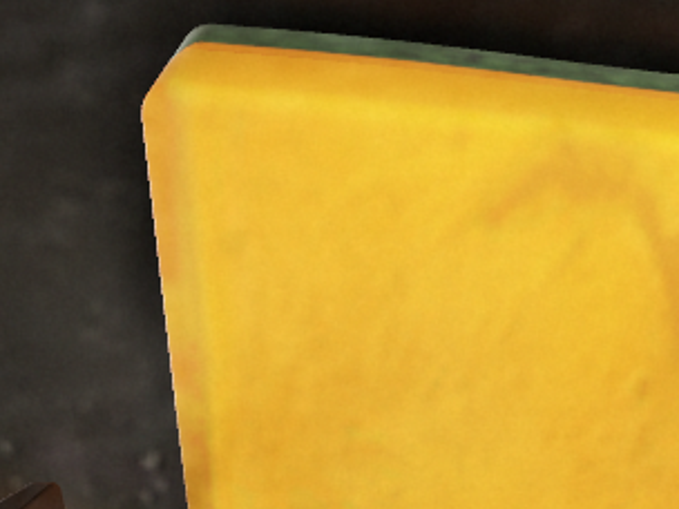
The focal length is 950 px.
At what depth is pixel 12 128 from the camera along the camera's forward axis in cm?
12.1

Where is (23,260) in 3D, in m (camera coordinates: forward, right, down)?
(0.130, -0.040, 0.001)

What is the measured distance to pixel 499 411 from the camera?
10.7 cm

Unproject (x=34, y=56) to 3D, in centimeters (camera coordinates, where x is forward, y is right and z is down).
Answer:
(11.6, -3.4, -2.2)

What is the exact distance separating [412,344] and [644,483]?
0.115ft

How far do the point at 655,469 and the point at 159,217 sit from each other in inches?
2.52

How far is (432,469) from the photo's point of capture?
11.2 cm

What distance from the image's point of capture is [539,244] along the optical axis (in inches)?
3.79

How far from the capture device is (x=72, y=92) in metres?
0.118

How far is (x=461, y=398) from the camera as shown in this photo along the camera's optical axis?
0.106 m

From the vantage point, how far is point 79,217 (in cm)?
12.6

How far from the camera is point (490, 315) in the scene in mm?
101

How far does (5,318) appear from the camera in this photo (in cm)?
13.5

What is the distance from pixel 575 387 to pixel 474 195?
2.7 cm

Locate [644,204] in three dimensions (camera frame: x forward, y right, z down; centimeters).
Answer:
(9.3, 3.1, -0.5)
